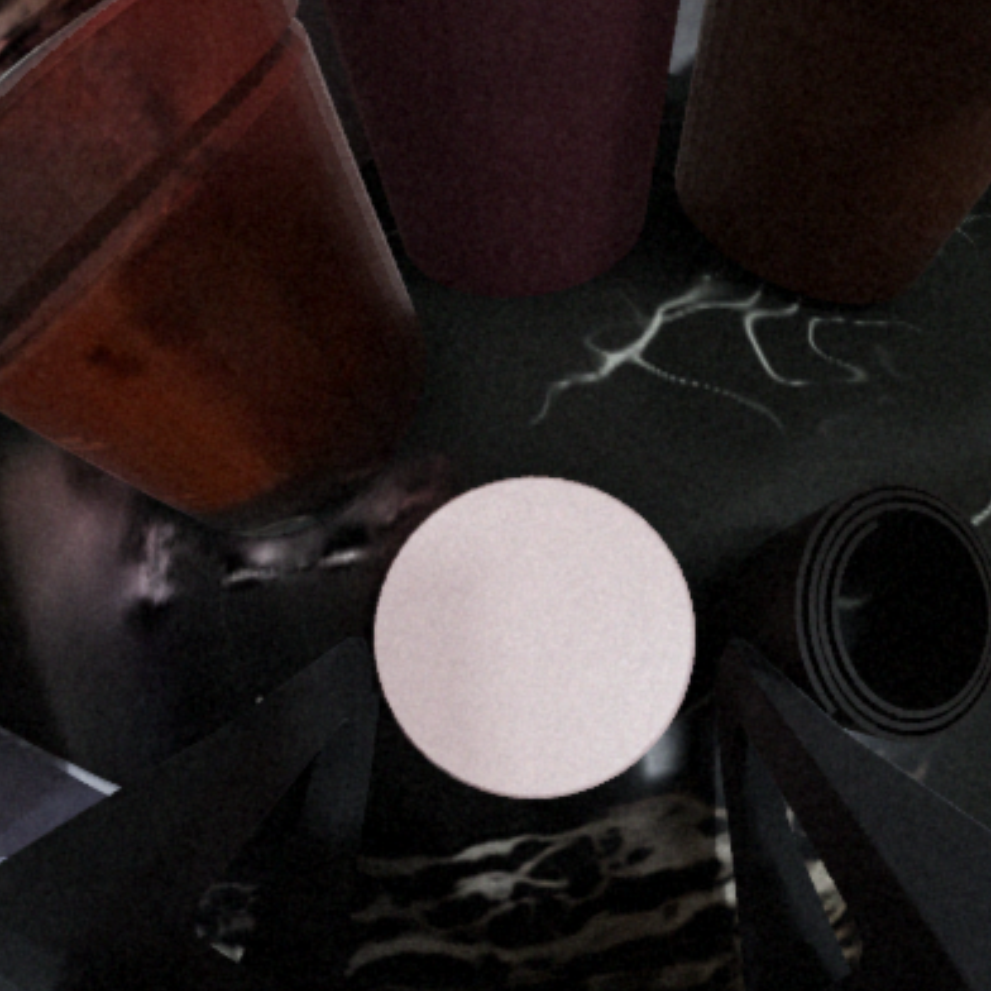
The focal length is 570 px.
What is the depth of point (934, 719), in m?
0.07
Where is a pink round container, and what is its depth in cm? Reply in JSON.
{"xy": [562, 615], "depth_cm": 8.7}
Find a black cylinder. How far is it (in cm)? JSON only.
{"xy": [936, 661], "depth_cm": 8.5}
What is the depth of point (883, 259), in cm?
10.4
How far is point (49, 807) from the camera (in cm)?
7.9
